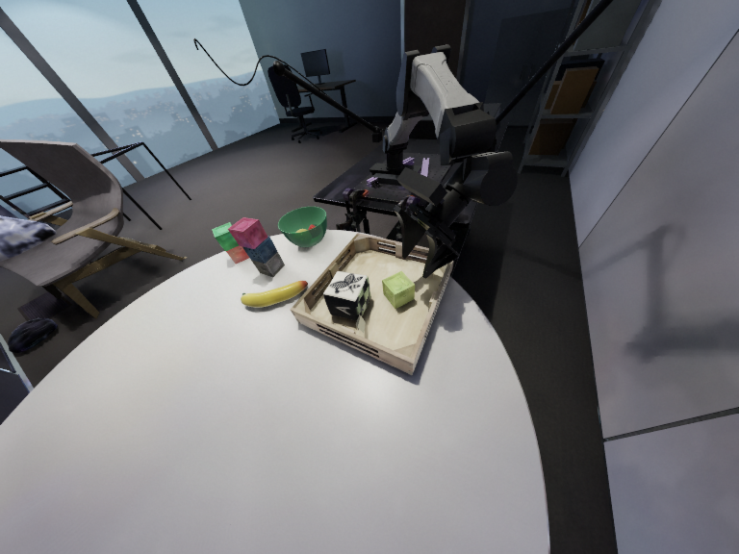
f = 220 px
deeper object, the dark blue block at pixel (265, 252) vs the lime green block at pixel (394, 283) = dark blue block
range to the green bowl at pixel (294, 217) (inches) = 29
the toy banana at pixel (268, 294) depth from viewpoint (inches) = 21
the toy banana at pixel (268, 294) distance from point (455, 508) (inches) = 20
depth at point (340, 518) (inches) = 12
